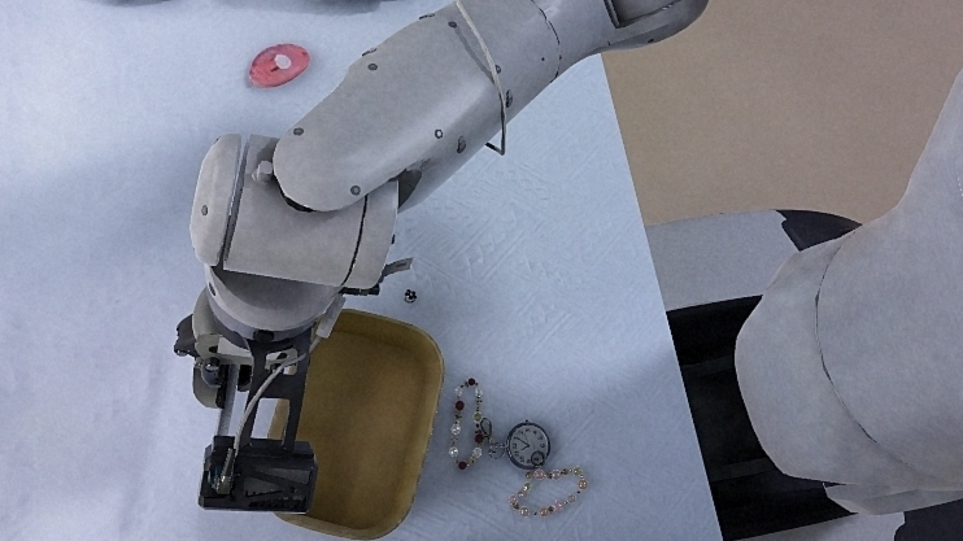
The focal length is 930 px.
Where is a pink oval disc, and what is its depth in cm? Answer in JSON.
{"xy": [282, 61], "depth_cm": 89.5}
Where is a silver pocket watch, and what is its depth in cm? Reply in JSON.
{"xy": [524, 441], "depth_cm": 81.9}
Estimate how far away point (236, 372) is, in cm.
70.7
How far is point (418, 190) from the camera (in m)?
0.551
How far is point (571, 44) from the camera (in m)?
0.616
